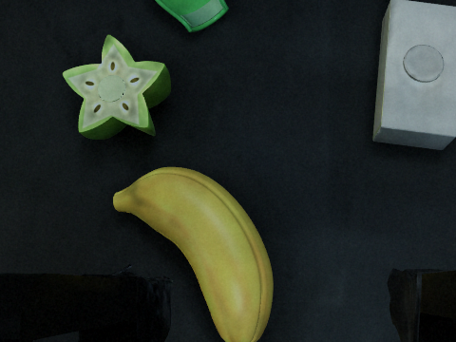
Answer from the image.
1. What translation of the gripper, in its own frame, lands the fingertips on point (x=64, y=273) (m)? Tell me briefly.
It's 0.100 meters left, 0.028 meters down and 0.091 meters forward.
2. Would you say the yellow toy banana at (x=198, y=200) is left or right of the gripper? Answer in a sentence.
The yellow toy banana at (x=198, y=200) lies to the gripper's left.
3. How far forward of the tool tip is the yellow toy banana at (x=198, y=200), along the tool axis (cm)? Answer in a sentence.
Only counting the approach direction, the yellow toy banana at (x=198, y=200) is forward of the fingertip plane by 7.5 centimeters.
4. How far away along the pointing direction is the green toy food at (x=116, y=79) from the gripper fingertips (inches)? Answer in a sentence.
For the fingertips to be even with the green toy food at (x=116, y=79), the arm must advance 3.9 inches.
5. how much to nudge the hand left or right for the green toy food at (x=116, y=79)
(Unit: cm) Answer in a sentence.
Measured left/right from the fingertips, the green toy food at (x=116, y=79) sits 7.4 centimeters left.
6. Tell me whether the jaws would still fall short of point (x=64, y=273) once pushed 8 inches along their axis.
No
